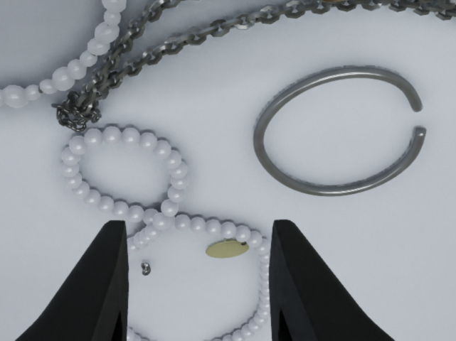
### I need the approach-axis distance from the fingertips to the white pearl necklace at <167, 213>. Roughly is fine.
~0.13 metres.

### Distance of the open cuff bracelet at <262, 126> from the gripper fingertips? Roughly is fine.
~0.15 metres.

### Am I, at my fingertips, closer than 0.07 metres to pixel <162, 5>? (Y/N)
N.

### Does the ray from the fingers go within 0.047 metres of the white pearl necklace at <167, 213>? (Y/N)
N.

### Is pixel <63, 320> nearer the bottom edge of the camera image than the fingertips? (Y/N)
Y.

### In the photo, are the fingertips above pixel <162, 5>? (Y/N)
N.

